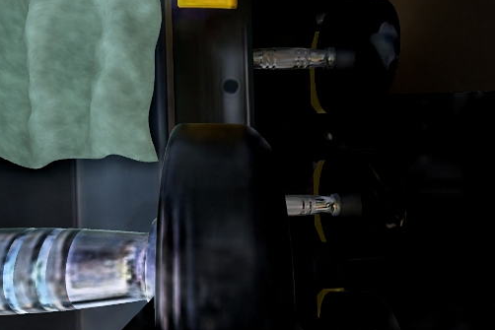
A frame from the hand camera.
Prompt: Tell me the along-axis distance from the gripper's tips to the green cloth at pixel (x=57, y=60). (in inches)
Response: 5.0 in

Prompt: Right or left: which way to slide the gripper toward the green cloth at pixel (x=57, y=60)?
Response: left

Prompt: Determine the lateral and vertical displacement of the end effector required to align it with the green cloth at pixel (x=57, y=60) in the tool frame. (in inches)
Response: left: 3.8 in, up: 2.7 in

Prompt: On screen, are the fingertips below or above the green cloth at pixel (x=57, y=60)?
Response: below

